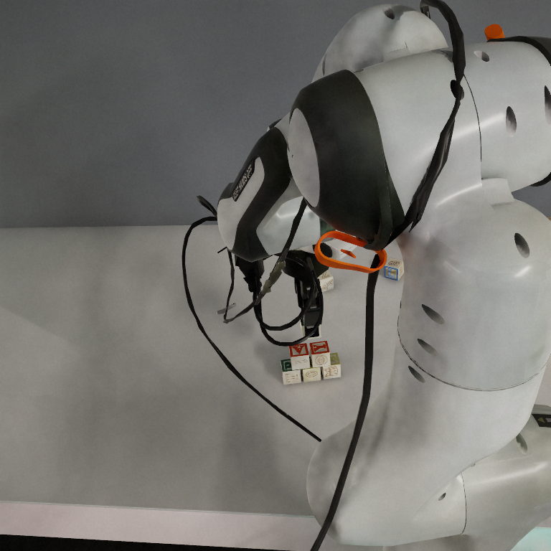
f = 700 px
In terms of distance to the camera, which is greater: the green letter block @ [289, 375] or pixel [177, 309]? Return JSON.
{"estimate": "pixel [177, 309]"}
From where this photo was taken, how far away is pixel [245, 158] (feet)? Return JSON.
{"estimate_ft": 4.9}
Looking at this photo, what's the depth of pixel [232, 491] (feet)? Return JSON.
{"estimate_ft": 3.3}
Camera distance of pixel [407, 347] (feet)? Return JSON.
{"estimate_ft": 1.6}
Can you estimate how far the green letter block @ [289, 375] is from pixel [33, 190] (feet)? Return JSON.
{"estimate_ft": 2.7}
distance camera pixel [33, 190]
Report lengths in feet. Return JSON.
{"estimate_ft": 5.3}
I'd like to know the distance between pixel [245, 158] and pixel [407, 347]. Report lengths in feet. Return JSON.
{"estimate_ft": 3.5}
